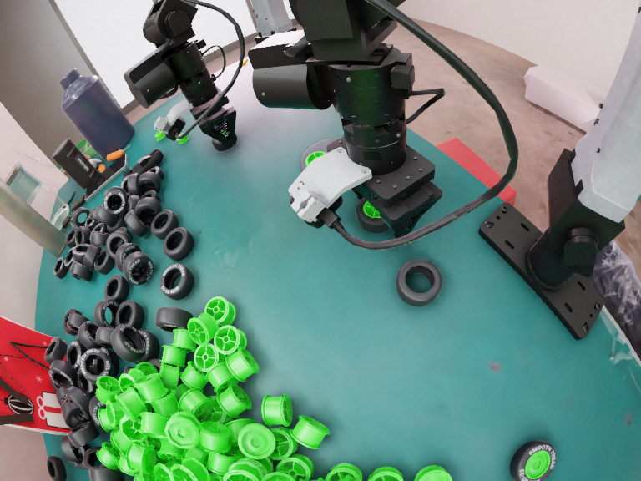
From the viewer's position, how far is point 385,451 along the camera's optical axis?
0.688 ft

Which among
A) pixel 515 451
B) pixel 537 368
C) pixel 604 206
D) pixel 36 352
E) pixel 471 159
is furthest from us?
pixel 471 159

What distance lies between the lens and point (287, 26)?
0.44 metres

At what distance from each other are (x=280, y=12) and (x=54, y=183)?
3.257 feet

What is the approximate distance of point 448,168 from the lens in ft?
1.22

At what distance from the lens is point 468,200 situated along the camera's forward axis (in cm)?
33.6

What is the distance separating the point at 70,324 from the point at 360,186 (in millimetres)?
484

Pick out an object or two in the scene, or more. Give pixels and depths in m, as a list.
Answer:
- black tire [124, 204]: 0.432 m
- dark blue container [79, 108]: 0.487 m
- green wheel hub [202, 403]: 0.221 m

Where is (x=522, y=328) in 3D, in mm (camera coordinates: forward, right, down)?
(238, 224, 98)

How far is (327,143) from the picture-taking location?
1.401 feet

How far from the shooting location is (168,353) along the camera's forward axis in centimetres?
27.3

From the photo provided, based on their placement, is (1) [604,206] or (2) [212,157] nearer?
(1) [604,206]

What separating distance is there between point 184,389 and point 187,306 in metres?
0.12

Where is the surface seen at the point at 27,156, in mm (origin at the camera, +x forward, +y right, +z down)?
(542, -1031, -296)

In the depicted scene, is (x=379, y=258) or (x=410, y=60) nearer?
(x=410, y=60)

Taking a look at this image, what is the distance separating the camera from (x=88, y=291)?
39.3 centimetres

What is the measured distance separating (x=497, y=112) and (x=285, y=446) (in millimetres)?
315

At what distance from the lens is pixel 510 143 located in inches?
4.20
